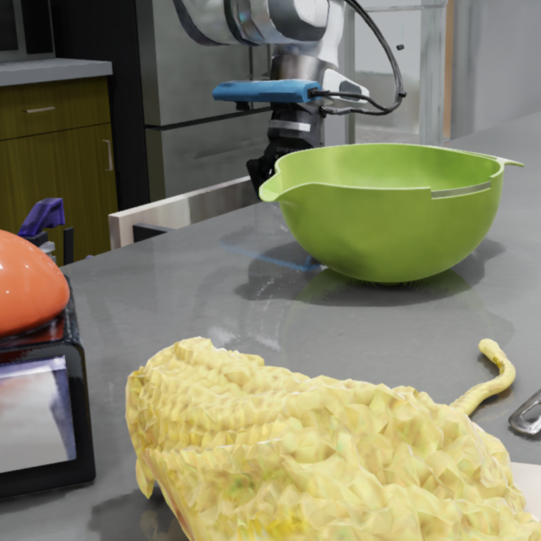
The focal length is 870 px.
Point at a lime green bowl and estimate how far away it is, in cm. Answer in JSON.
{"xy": [352, 188], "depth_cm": 62.7}
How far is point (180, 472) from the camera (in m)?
0.335
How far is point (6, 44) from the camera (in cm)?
258.1
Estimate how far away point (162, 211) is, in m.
1.129
